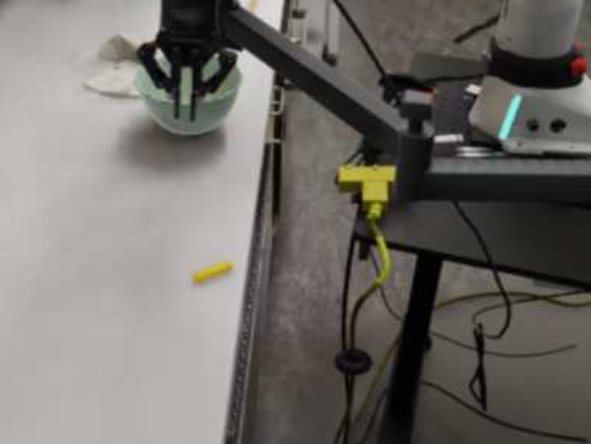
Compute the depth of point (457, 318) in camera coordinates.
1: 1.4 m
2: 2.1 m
2
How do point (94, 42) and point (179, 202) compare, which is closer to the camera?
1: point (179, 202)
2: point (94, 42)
1
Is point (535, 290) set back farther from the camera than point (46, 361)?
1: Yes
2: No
1
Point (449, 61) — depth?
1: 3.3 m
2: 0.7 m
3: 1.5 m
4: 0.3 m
3
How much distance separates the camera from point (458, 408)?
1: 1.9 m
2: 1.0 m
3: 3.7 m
1
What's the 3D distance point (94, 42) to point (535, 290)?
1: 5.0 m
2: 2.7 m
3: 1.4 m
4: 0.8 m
3
